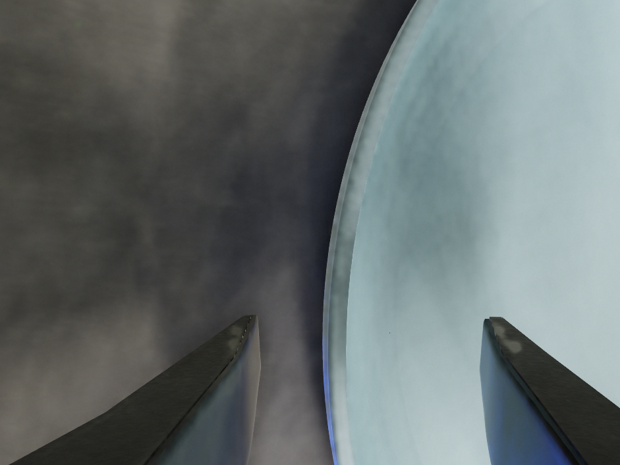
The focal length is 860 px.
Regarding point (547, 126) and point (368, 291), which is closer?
point (368, 291)

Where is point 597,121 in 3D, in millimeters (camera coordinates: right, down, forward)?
(62, -24, 183)

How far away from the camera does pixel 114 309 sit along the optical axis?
141 mm

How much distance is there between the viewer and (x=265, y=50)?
0.151 meters

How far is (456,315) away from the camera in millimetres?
168

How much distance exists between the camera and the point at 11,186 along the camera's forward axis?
0.437 feet

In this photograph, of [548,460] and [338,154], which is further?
[338,154]

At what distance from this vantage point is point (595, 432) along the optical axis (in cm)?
9.1

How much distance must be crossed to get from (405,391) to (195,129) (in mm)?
63

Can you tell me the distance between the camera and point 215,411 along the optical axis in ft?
0.345

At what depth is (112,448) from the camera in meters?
0.090

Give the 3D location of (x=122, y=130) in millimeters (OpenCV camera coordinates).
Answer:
(-30, -16, 140)

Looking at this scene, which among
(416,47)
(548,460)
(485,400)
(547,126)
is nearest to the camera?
(548,460)

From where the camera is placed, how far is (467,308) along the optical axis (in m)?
0.170

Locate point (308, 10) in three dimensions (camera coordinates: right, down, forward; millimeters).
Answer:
(0, -40, 154)

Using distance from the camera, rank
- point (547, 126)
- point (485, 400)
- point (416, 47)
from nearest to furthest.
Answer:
point (485, 400) < point (416, 47) < point (547, 126)

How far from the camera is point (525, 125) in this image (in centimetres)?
17.4

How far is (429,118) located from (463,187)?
16 millimetres

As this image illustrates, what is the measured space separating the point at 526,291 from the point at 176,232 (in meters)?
0.075

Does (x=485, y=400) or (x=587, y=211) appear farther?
(x=587, y=211)

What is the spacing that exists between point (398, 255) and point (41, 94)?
0.068 m

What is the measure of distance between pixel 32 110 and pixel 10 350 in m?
0.037
